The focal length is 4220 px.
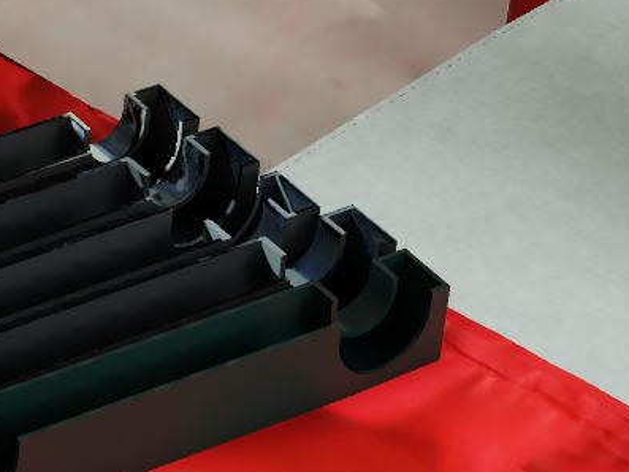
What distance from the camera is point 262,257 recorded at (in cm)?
128.3

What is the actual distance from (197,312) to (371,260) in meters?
0.062

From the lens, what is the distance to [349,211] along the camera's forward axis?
129.9 cm

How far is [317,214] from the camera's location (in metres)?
1.299

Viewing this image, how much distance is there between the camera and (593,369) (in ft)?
5.286

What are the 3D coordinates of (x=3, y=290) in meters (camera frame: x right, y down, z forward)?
(-0.093, 0.016, 1.259)

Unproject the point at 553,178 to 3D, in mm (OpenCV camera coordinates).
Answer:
(97, -23, 1716)

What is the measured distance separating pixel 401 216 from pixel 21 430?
1.590 feet

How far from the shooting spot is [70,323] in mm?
1245

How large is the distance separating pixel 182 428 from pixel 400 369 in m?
0.082

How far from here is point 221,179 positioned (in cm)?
133.2

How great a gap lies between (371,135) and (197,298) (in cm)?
46.1

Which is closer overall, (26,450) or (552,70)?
(26,450)

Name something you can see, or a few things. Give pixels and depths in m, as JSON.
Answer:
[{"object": "black plastic holder", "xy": [344, 350], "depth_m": 1.284}]

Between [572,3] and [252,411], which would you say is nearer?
[252,411]

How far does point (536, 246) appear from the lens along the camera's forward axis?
65.95 inches

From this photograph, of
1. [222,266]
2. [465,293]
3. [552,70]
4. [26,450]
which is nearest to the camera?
[26,450]

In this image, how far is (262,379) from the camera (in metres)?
1.239
